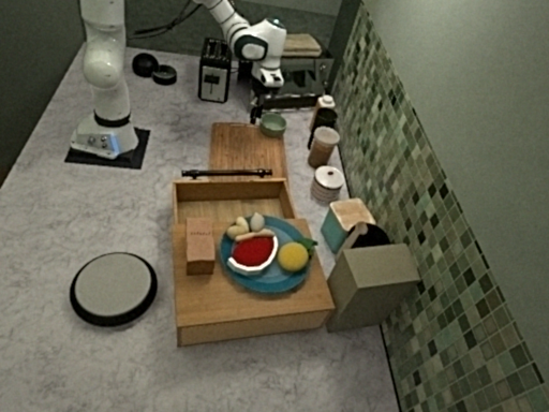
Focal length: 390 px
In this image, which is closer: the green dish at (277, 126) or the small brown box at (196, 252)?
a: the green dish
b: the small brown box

b

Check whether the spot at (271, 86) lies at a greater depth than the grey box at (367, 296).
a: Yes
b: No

a

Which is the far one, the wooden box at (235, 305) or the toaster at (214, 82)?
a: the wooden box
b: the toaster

b

